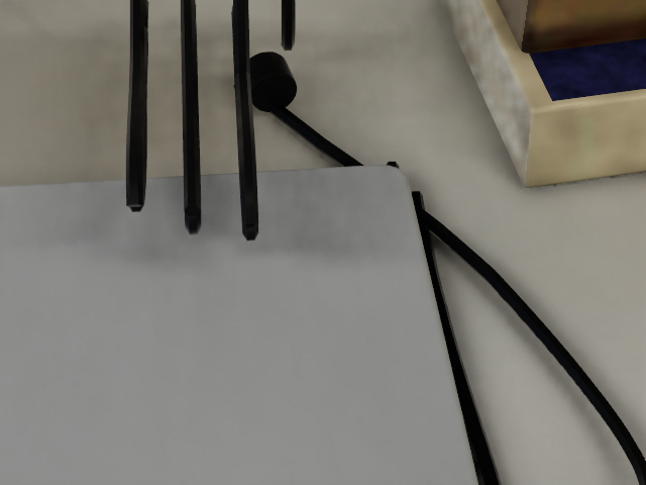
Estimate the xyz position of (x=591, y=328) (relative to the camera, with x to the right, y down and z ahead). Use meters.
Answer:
(0.099, 0.032, 0.824)

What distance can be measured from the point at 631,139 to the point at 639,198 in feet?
0.076

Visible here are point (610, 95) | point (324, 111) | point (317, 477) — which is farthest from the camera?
point (324, 111)

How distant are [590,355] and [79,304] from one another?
18.7 centimetres

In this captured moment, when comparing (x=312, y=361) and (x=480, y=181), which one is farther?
(x=480, y=181)

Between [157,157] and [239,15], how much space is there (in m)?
0.099

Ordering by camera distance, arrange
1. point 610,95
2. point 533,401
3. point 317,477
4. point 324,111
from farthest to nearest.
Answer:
point 324,111, point 610,95, point 533,401, point 317,477

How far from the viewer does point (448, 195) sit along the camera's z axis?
2.892ft

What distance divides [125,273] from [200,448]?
0.309ft

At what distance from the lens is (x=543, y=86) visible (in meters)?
0.869

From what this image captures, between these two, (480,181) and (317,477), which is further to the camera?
(480,181)

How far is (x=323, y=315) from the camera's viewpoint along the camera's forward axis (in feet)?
2.647

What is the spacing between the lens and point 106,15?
0.973 metres

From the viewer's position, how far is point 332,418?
76.8 cm

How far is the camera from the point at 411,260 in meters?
0.830

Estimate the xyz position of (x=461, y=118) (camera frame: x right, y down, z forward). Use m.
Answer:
(0.057, -0.051, 0.919)

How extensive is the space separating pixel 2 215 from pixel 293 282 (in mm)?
117

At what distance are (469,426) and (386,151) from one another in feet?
0.530

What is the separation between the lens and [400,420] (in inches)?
30.19

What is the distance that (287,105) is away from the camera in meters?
0.918

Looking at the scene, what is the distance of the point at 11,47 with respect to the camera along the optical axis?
0.955 meters

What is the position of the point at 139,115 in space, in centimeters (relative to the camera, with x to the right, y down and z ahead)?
(-6.7, -4.6, 81.3)
